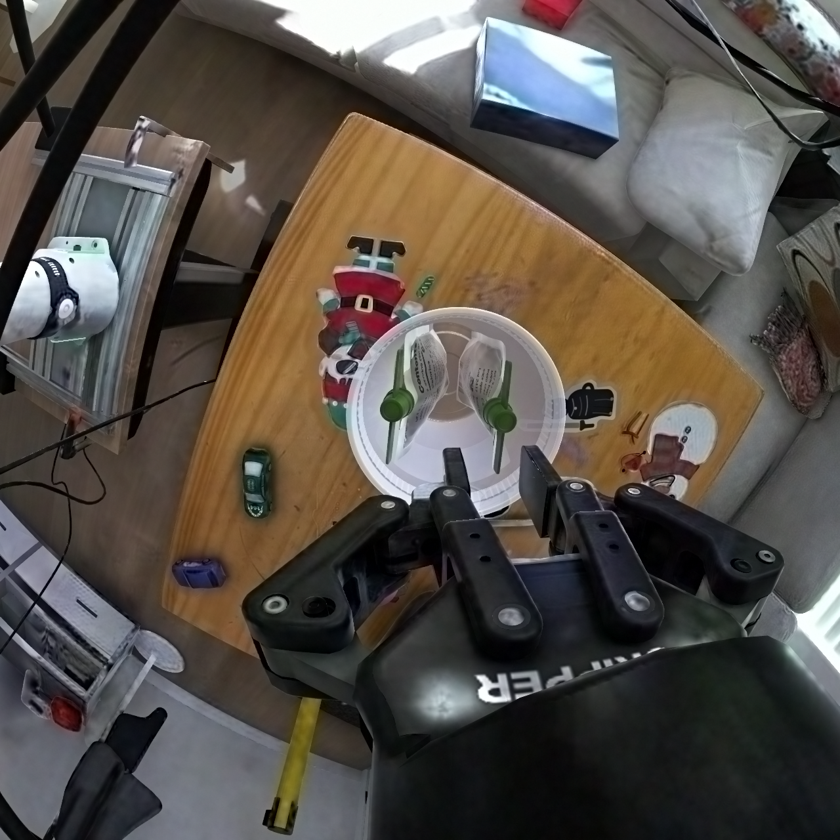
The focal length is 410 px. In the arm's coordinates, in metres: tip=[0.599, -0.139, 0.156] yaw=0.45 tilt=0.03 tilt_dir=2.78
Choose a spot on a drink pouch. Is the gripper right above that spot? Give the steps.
Drink pouch: pixel (430, 372)
Spot straight below the gripper: (455, 379)
Gap right in the image ≈ -0.023 m
Gap up in the image ≈ 0.020 m
Image right, in the arm's axes = (cos(yaw), sin(yaw)) = (cos(0.45), sin(0.45)) = (0.900, 0.435)
Image up, in the arm's axes = (-sin(yaw), cos(yaw)) = (-0.435, 0.900)
Move = gap right × image right + gap up × image up = -0.023 × (0.900, 0.435) + 0.020 × (-0.435, 0.900) = (-0.029, 0.008) m
Target = tip + move = (0.599, -0.139) + (-0.029, 0.008) = (0.570, -0.131) m
Length of the move = √((-0.029)² + 0.008²) = 0.030 m
Lined up (within 0.02 m)? 0.030 ≥ 0.02, so no
